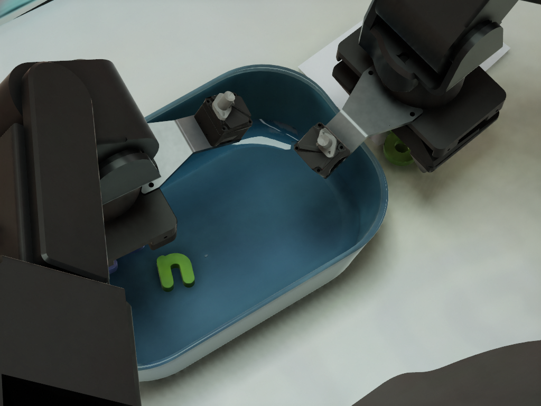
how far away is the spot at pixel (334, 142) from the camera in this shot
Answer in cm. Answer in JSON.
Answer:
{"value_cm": 135}
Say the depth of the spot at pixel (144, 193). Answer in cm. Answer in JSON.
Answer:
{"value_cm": 131}
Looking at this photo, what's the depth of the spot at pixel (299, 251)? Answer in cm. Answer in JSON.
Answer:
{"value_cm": 145}
